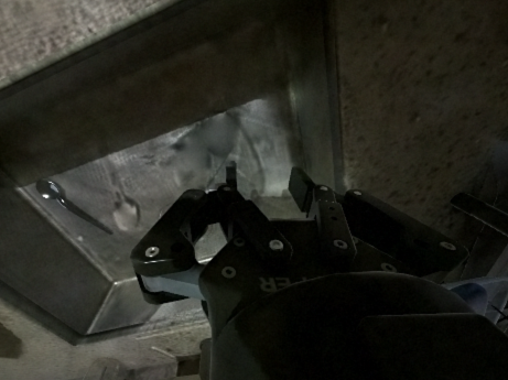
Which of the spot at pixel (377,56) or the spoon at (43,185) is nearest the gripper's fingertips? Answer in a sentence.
Of the spot at pixel (377,56) and the spoon at (43,185), the manipulator's fingertips sit nearer to the spot at pixel (377,56).
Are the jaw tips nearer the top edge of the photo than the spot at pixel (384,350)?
Yes.
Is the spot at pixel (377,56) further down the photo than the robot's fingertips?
No.
